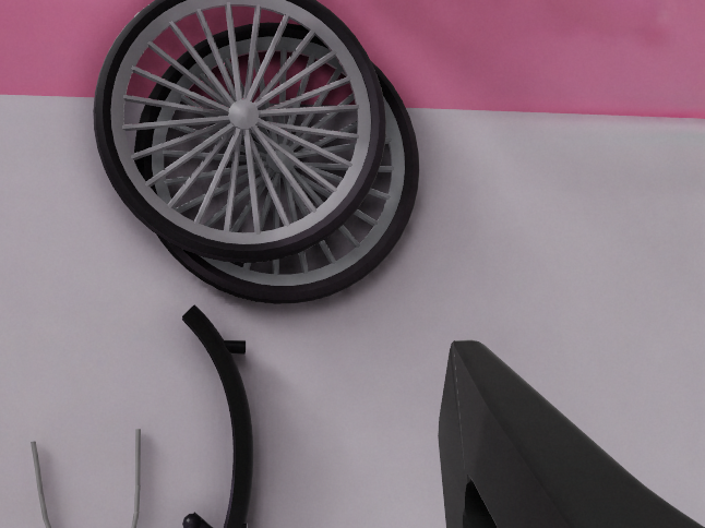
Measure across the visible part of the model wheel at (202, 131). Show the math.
True size ≈ 6.9 cm
Opposite edges: (93, 131), (386, 131)
Apparent size = 386 - 93 = 293 px
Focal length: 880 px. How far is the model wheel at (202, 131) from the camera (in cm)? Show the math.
Depth = focal length * true size / apparent size = 880 * 6.9 / 293 = 20.7 cm
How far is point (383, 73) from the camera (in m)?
0.219
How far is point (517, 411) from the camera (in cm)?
7.4
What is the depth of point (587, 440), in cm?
6.9
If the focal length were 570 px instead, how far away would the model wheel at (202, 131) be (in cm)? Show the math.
Depth = focal length * true size / apparent size = 570 * 6.9 / 293 = 13.4 cm
